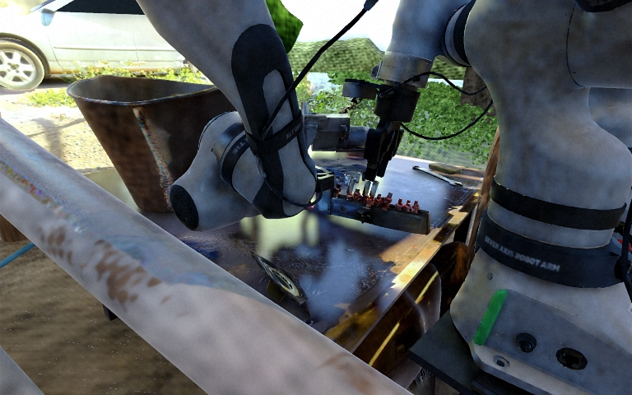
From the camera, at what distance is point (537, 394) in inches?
12.31

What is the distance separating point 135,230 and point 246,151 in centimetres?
17.5

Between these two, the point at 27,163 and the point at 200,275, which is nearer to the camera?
the point at 200,275

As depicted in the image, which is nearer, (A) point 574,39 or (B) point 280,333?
(B) point 280,333

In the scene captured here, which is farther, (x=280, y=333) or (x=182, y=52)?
(x=182, y=52)

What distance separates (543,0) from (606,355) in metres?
0.316

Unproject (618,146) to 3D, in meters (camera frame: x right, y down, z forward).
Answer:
(0.264, -0.044, 0.285)

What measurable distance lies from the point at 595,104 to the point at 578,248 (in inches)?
18.93

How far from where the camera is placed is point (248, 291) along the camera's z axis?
0.863 ft

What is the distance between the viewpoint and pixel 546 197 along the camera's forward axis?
0.297m

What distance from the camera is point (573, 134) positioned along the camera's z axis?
29.0 cm

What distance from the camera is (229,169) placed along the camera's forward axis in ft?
1.405

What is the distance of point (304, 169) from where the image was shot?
1.339 ft

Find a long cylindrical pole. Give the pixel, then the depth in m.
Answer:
[240, 358], 0.219 m

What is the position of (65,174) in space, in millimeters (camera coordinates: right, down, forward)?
(-256, -23, 334)

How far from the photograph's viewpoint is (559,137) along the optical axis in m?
0.290

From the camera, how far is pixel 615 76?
0.259m

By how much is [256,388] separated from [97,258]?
168 mm
